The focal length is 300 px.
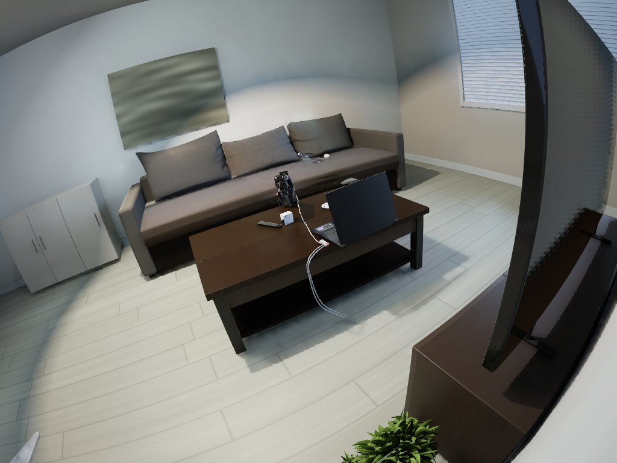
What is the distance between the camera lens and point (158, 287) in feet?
6.608

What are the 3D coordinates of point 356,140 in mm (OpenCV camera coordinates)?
(542, -1033, 3291)

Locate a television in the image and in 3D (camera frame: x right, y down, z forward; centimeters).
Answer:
(575,82), at (45.9, -25.7, 33.1)

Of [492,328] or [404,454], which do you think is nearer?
[404,454]

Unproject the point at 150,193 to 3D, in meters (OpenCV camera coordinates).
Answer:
(-1.553, -0.376, 2.677)

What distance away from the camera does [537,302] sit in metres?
0.506

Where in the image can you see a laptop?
[349, 213]

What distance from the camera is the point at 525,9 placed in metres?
0.239

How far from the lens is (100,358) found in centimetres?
137.1

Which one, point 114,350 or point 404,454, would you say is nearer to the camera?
point 404,454

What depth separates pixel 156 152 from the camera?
8.364 feet

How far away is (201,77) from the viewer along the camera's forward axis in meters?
2.634

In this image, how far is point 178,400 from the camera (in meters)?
1.120

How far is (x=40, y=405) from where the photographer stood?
1.005 m

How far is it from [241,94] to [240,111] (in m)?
0.184

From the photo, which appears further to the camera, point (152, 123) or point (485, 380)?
point (152, 123)

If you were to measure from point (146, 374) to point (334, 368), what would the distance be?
94.8cm

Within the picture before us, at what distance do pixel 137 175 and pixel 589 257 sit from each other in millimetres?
3478

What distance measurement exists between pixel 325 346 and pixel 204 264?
693mm
